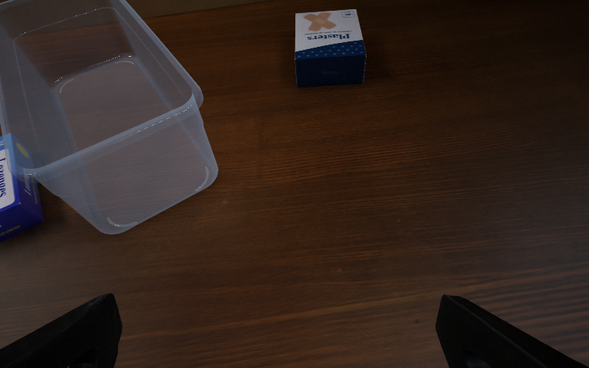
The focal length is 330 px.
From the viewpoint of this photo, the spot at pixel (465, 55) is 41 centimetres away.
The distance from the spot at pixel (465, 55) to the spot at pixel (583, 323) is 32 centimetres.
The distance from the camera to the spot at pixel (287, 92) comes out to 40 centimetres.
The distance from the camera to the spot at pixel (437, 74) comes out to 39 centimetres.
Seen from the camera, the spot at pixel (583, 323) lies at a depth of 22 centimetres.
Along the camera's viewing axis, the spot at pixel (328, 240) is 27 centimetres out.
